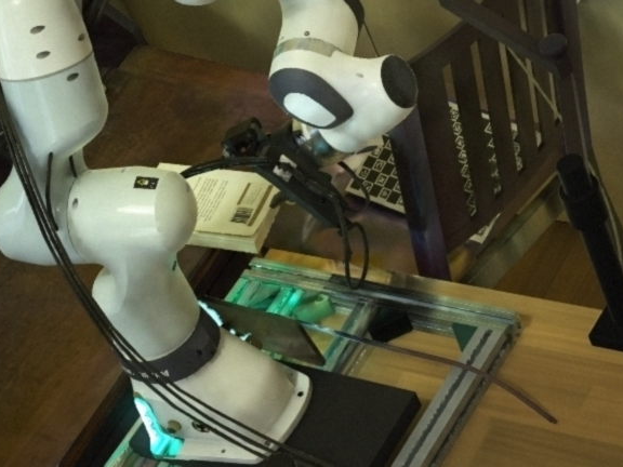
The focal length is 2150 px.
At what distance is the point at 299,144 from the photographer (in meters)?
2.759

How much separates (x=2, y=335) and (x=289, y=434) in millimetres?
529

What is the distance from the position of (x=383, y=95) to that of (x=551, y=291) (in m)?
1.220

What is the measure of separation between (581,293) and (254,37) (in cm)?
76.3

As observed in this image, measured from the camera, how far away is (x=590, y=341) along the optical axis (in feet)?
8.602

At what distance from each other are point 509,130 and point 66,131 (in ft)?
2.871

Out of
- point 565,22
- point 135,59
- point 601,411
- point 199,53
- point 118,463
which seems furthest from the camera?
point 199,53

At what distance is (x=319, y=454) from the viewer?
2.577 m

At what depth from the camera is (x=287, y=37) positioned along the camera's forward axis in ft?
8.752

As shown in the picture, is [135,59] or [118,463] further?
[135,59]

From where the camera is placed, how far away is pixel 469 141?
3.008 metres

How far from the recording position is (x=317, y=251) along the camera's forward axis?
3344 millimetres

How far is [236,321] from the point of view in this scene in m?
2.676

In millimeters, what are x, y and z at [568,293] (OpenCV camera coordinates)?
(450, 105, 3762)

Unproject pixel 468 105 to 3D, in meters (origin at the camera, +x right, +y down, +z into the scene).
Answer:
(0.217, -0.176, 2.956)

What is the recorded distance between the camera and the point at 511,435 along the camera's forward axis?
8.425 feet

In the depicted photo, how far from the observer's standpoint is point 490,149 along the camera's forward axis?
329.8 centimetres

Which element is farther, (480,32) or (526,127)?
(526,127)

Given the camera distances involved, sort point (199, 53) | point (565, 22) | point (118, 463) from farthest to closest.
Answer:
point (199, 53)
point (565, 22)
point (118, 463)

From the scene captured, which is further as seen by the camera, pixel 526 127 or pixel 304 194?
pixel 526 127

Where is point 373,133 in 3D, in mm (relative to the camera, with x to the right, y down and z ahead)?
(78, -125, 2694)

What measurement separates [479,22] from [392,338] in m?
0.420

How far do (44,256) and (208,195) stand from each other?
0.555 meters
